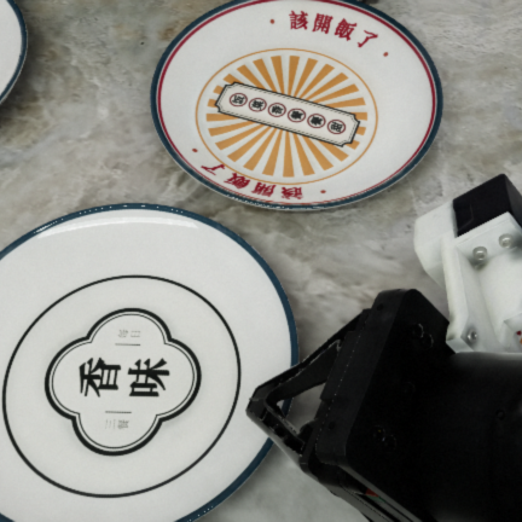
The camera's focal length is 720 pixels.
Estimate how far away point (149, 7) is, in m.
0.51
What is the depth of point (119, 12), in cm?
50.4
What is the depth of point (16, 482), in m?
0.33
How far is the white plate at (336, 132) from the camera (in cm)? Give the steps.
Actual size ~ 17.8 cm
Opposite edges: (150, 105), (443, 105)
Size in the image = 443 - 150 = 293 px
Depth = focal length * actual size / size in the image = 720 * 17.8 / 293 = 43.7 cm
